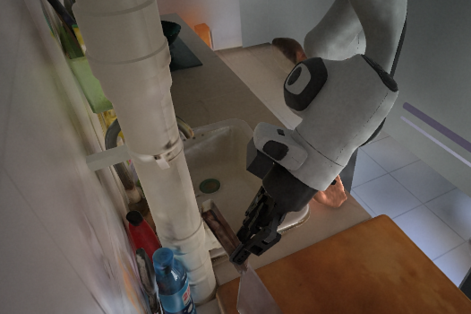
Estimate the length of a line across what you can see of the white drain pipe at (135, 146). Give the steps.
Physical size ≈ 12.6 cm
Edges: (86, 160), (179, 135)
Size in pixels = √((179 - 86)² + (160 - 135)²) = 96 px
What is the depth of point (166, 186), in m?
0.512
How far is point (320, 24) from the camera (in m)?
0.889
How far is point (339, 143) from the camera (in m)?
0.439
